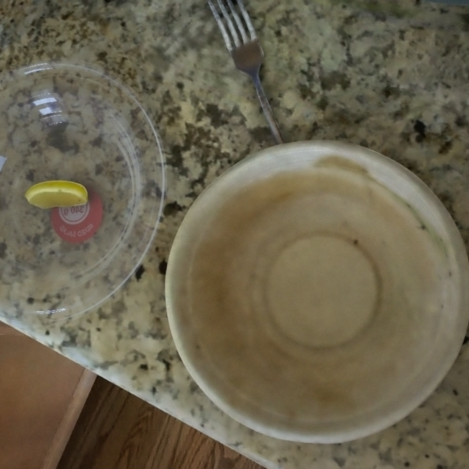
> Verify: width of the beige bowl located at (315, 330) > 30 cm?
no
> What would a ruler say the lemon slice is, lengthwise? No need to be exact. Tell me briefly.
Looks like 5 cm.
> How far apart, point to point, are the silver fork located at (249, 52) and the lemon slice located at (49, 193)? No need to be exact. Tell me briefly.
Close to 20 cm.
> Which is nearer in depth, the clear plastic lid located at (78, 126) or the beige bowl located at (315, 330)? Tell me briefly.
the beige bowl
